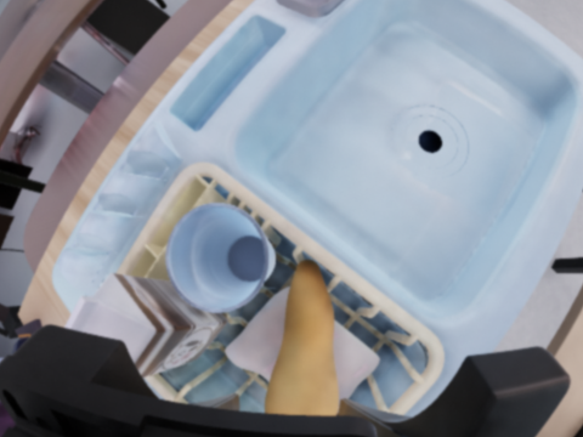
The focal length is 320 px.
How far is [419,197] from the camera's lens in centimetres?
21.8

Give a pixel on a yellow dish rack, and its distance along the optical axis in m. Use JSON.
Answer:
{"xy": [184, 189], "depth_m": 0.187}

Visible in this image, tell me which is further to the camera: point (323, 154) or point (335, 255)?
point (323, 154)

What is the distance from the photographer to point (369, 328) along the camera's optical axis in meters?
0.20

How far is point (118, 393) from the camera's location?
0.03 metres

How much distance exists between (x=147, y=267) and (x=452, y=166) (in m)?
0.23

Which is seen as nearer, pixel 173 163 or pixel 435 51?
pixel 173 163

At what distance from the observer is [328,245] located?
17.2cm

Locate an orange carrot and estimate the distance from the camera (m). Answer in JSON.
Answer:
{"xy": [309, 374], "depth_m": 0.156}

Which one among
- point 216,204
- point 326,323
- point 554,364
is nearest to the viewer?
point 554,364

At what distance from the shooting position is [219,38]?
8.05 inches

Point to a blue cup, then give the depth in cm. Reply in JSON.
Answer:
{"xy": [199, 255], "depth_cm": 16.9}

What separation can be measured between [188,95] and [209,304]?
0.484 feet

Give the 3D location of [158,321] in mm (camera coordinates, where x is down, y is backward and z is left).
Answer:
(46, -133, 60)

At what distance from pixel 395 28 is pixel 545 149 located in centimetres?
16.0

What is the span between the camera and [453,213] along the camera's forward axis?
8.33 inches

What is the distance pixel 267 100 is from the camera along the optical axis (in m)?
0.20

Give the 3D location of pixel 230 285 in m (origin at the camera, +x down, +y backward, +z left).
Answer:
(0.039, -0.182, 0.035)

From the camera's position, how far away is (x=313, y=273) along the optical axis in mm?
179

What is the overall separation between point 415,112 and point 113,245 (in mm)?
236
